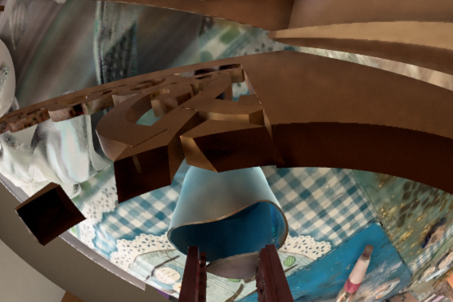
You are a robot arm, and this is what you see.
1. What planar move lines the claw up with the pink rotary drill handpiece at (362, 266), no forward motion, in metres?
Right by 0.151 metres and down by 0.120 metres
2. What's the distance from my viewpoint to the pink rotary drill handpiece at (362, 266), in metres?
0.177 metres
